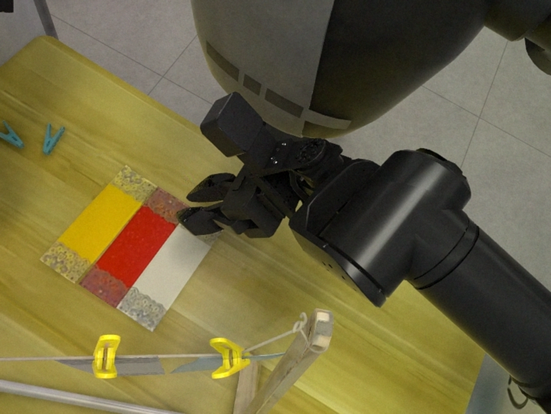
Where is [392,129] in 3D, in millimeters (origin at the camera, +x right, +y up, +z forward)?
(477, 318, 1883)

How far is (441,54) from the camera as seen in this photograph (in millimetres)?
392

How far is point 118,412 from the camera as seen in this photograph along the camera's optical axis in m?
0.652

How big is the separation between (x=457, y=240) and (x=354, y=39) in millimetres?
183

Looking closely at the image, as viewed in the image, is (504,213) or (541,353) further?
(504,213)

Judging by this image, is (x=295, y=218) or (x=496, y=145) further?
(x=496, y=145)

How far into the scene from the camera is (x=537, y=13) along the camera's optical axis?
1.111ft

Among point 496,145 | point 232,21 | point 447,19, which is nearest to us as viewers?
point 447,19

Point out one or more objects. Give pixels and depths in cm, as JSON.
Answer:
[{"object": "red rectangular strip", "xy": [139, 251], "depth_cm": 75.9}, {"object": "yellow rectangular strip", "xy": [102, 215], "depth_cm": 77.0}, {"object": "white rectangular strip", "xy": [177, 268], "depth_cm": 76.1}, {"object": "wooden drying stand", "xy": [293, 360], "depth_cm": 36.4}, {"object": "teal clothes clip", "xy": [52, 141], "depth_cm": 78.9}, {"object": "yellow clothes clip", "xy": [103, 347], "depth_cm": 30.9}]

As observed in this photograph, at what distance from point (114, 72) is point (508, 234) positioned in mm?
1638

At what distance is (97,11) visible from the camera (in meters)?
1.818

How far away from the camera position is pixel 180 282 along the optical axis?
0.754m

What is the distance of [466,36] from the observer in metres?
0.382

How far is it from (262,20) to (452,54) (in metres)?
0.169

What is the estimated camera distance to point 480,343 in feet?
1.261

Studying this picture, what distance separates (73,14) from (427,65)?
1.777 metres

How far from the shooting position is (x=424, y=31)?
0.363 meters

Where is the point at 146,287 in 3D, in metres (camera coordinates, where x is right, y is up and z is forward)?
(-0.207, -0.129, 0.741)
